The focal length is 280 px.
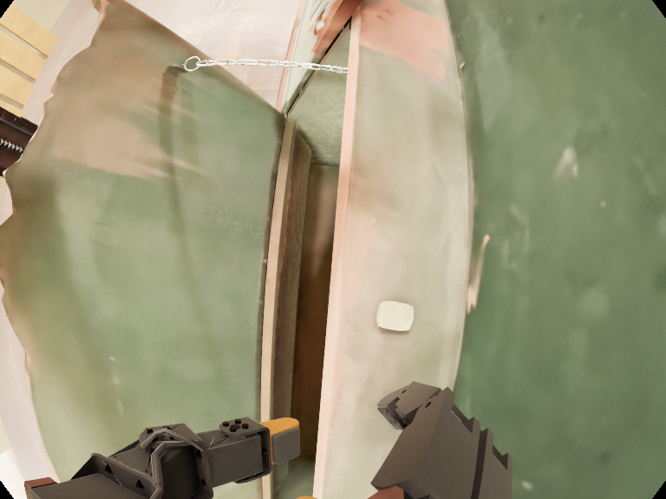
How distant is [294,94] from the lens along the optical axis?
465mm

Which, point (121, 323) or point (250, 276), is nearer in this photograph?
point (121, 323)

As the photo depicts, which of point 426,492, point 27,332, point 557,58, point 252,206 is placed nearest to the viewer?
point 426,492

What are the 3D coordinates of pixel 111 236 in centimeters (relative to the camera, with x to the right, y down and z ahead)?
(-25.2, -1.5, 24.8)

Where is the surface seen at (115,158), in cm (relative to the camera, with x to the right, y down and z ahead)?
(-25.0, -10.5, 24.1)

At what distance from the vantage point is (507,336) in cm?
17.1

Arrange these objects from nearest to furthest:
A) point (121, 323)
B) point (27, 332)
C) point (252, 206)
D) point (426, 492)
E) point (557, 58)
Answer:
point (426, 492), point (557, 58), point (27, 332), point (121, 323), point (252, 206)

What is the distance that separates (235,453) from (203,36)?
198.0 centimetres

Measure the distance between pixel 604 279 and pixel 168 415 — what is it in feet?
1.613

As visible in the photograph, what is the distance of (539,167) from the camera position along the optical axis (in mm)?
148

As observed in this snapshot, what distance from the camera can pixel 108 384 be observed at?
0.762ft

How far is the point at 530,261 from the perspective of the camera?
0.158m

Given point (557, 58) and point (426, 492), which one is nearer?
point (426, 492)

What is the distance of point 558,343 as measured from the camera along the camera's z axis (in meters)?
0.121

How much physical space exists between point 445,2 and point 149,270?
543 mm

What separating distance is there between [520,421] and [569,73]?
0.230 metres

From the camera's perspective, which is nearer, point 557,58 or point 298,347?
point 557,58

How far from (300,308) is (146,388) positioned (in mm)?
527

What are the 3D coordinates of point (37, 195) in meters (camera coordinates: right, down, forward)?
(-0.291, -0.053, 0.160)

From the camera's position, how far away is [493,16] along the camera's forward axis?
169 mm

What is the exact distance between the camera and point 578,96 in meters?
0.103

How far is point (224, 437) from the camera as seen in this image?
121 millimetres

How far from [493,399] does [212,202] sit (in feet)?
1.390
